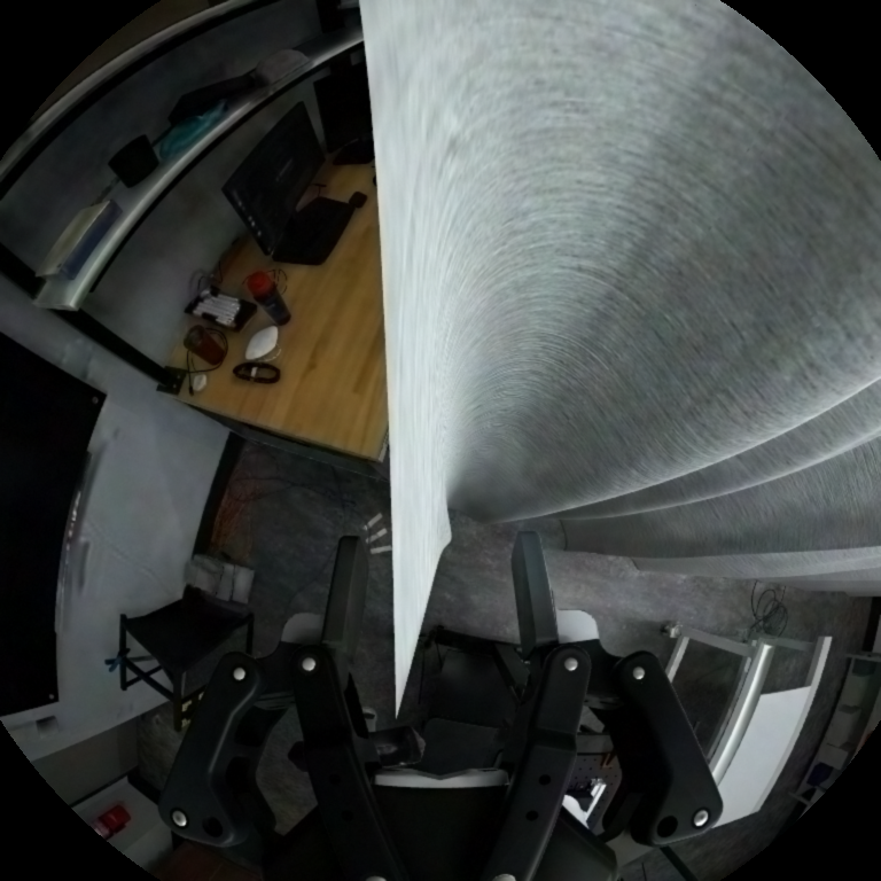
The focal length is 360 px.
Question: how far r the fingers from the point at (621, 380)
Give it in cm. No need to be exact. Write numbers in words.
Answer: Fifteen centimetres.

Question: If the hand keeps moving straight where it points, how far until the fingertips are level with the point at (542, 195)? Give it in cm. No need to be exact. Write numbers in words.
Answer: Seven centimetres.

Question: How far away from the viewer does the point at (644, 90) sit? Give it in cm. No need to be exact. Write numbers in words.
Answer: Six centimetres.

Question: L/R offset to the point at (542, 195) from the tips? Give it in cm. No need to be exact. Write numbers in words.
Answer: Right four centimetres.

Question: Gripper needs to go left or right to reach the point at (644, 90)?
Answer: Right.

